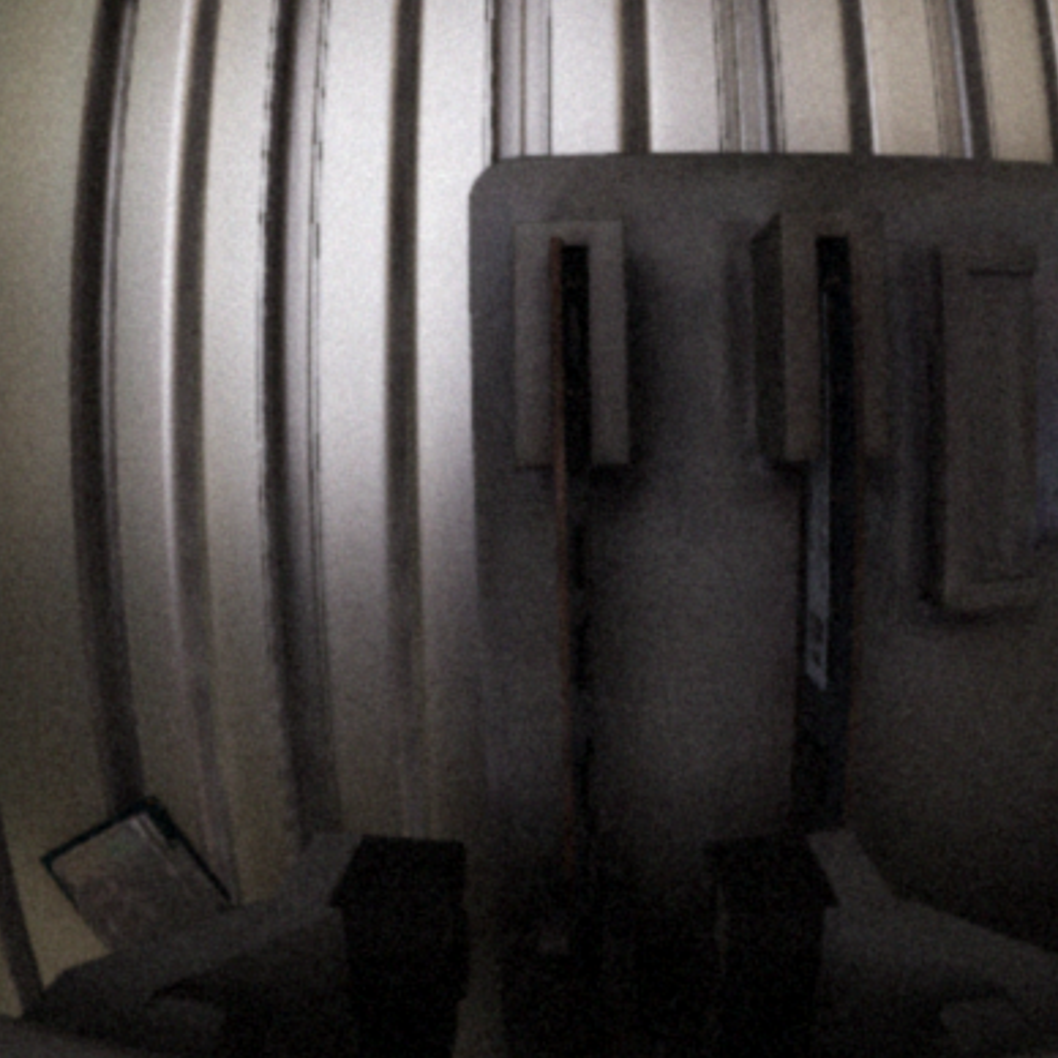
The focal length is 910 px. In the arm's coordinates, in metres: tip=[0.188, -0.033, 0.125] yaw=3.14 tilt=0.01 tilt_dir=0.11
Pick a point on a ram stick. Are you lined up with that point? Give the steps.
Ram stick: pixel (576, 868)
Going straight down, the gripper lands at: (587, 735)
Offset right in the picture ≈ -0.001 m
Offset up in the picture ≈ -0.014 m
Picture right, in the arm's axes = (cos(yaw), sin(yaw)) = (cos(3.14), sin(3.14)) = (-1.000, 0.002)
Picture up, in the arm's axes = (-sin(yaw), cos(yaw)) = (-0.002, -1.000)
Move = offset right * picture right + offset up * picture up = -0.001 * (-1.000, 0.002) + (-0.014) * (-0.002, -1.000) = (0.001, 0.014) m
Target = tip + move = (0.188, -0.033) + (0.001, 0.014) = (0.189, -0.019) m
Length of the move = sqrt(0.001^2 + 0.014^2) = 0.014 m
Lined up (within 0.02 m)? 0.014 < 0.02, so yes
